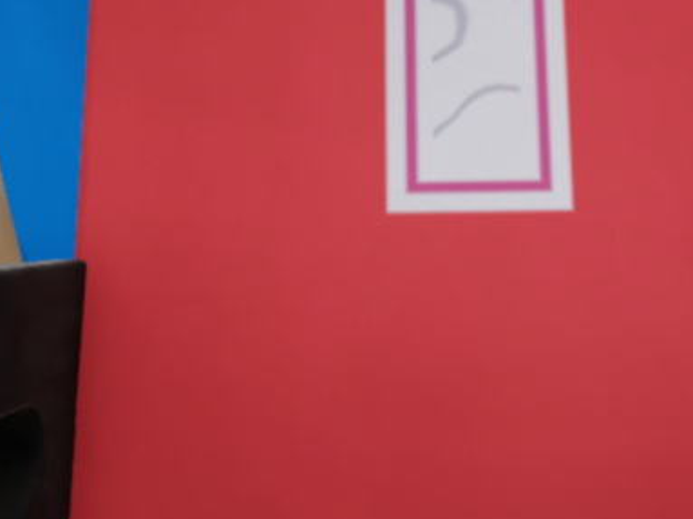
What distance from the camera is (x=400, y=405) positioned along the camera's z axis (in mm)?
84

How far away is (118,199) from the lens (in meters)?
0.090

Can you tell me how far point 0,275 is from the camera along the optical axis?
7.1cm

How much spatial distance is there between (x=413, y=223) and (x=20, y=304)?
3.1cm

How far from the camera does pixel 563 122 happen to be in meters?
0.088

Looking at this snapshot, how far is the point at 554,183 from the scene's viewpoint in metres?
0.087

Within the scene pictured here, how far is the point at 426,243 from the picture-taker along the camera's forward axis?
0.087 metres

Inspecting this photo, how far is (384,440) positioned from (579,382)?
0.053 ft

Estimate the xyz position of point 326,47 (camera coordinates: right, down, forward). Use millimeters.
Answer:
(-2, -18, 91)

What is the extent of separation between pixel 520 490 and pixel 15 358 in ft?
0.127

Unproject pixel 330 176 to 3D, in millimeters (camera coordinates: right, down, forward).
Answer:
(-1, -7, 89)

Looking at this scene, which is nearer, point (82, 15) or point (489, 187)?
point (489, 187)

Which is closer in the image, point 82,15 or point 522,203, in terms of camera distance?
point 522,203

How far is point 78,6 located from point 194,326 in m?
0.119

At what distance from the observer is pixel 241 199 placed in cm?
8.9

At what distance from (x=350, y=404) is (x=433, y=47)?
31 millimetres

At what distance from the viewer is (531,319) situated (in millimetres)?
85

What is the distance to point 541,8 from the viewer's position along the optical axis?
0.090 meters

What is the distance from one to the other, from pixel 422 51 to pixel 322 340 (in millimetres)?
26

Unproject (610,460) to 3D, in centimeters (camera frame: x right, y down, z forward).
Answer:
(2.1, 1.6, 8.2)

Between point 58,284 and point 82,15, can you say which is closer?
point 58,284
